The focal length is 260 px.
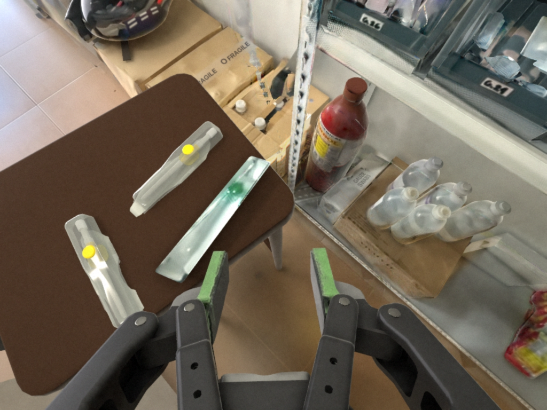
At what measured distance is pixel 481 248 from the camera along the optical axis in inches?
31.44

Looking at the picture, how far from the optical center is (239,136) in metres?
0.298

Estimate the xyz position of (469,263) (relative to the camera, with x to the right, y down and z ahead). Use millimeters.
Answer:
(662, 198, 880)

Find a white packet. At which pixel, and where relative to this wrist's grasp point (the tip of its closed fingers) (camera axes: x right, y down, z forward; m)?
(104,283), offset (-0.152, 0.037, 0.078)

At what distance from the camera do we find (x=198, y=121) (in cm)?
30.6

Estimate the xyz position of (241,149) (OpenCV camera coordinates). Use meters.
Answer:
(-0.036, -0.063, 0.292)

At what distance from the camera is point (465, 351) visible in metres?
0.791

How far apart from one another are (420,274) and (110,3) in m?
1.229

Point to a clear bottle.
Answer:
(424, 219)

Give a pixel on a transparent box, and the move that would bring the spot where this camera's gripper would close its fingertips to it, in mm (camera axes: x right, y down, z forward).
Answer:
(529, 266), offset (715, 136, 566)

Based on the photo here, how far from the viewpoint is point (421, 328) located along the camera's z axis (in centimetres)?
9.6

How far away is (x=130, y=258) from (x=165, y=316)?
0.167m

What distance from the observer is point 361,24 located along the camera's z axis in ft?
0.940

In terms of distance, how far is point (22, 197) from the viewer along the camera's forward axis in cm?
27.8

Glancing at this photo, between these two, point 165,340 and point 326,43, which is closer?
point 165,340

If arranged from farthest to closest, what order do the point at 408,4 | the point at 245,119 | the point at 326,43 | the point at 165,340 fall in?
the point at 245,119
the point at 326,43
the point at 408,4
the point at 165,340

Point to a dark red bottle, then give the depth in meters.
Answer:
(332, 155), 0.722 meters

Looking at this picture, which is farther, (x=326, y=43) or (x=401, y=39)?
(x=326, y=43)

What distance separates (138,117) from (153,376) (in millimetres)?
289

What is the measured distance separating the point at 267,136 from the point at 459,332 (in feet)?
2.823

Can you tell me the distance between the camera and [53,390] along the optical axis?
0.222 m
